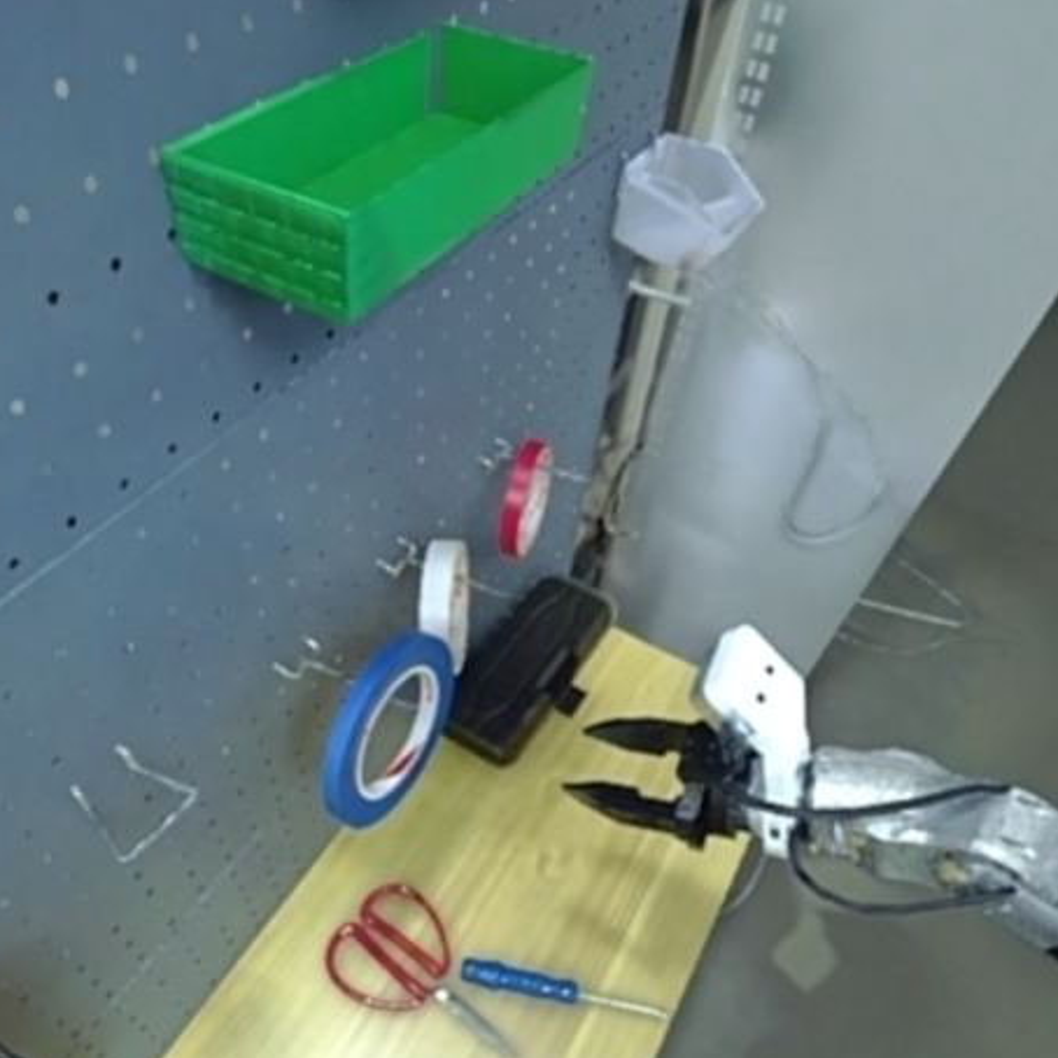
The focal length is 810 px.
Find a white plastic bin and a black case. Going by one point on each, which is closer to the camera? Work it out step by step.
White plastic bin: pixel (688, 229), depth: about 58.1 cm
Black case: pixel (530, 662), depth: about 77.3 cm
Depths: 58.1 < 77.3
Closer: white plastic bin
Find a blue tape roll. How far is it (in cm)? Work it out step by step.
Pixel: (348, 802)
Edges: (341, 822), (434, 636)
Apparent size = sqrt((434 - 341)^2 + (822 - 636)^2) = 208 px
True size: about 11.6 cm
Depth = focal length * true size / apparent size = 810 * 11.6 / 208 = 45.2 cm
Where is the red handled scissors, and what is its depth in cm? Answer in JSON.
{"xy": [457, 1003], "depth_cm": 60.3}
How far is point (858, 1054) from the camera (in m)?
1.146
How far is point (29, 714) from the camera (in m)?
0.318
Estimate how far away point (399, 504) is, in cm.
51.4
